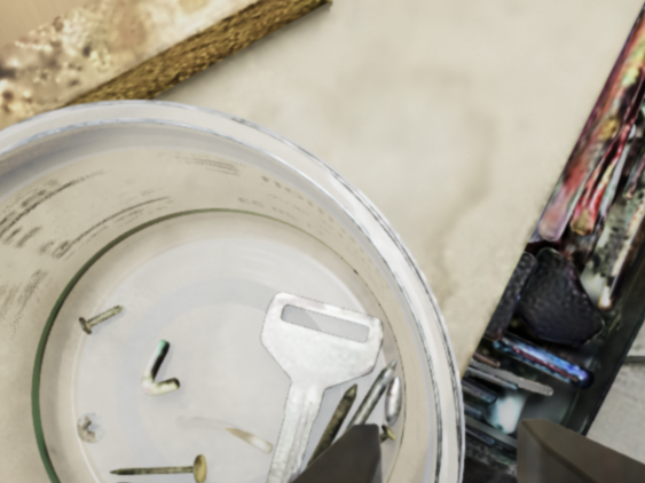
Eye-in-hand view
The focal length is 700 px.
[request] The point at (314,25): how do the jaws need to move on all three axes to get there, in cm? Use a full sentence.
[reply] Relative to the jaws and in their own frame, the point at (314,25) is 2.6 centimeters to the left, 7.2 centimeters up and 10.3 centimeters forward.
[request] does the gripper's pointing line pass within 5 centimeters of the flat metal key at pixel (338,364)
[reply] yes
[request] Forward gap along the gripper's pointing direction between gripper tips and the flat metal key at pixel (338,364), in cm? Use a full sentence.
[reply] The gripper's remaining advance to be level with the flat metal key at pixel (338,364) is 7.0 centimeters.
